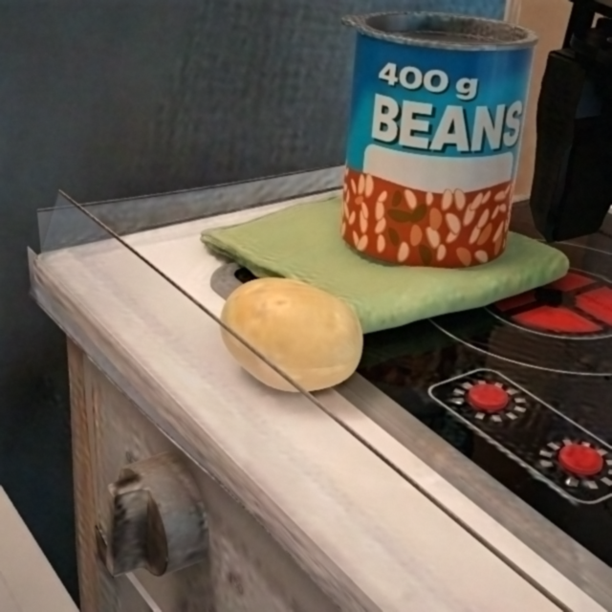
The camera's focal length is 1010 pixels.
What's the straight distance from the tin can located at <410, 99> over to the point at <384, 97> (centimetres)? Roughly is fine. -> 1 centimeter
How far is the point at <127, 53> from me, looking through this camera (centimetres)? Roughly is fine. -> 47 centimeters
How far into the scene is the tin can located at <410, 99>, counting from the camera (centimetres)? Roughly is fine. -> 34 centimeters
